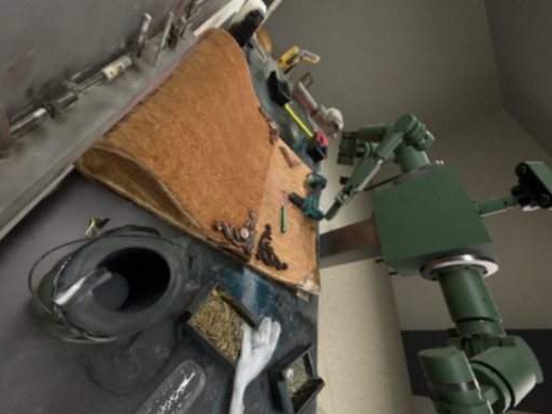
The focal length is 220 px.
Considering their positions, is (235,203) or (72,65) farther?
(235,203)

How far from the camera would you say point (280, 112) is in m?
1.179

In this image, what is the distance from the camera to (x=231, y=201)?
0.608 m

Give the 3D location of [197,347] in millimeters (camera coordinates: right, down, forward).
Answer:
(-171, 302, 469)

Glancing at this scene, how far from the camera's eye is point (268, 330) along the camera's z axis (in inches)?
23.22

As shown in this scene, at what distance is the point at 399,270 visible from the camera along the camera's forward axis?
800 mm

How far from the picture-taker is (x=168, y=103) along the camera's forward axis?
0.447 meters

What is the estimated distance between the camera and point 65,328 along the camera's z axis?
24.1cm

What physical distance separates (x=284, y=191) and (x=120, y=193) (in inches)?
21.32

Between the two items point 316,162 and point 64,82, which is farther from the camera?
point 316,162

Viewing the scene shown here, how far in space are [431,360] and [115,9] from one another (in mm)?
635

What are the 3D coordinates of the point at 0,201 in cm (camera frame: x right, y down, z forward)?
(-22.5, -0.5, 17.8)

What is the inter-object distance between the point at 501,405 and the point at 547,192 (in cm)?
53.7

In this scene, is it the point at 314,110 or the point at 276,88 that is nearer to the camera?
the point at 276,88

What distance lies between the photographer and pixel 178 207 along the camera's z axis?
0.451 m

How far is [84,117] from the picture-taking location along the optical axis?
24.5 cm

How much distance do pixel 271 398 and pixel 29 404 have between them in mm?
466
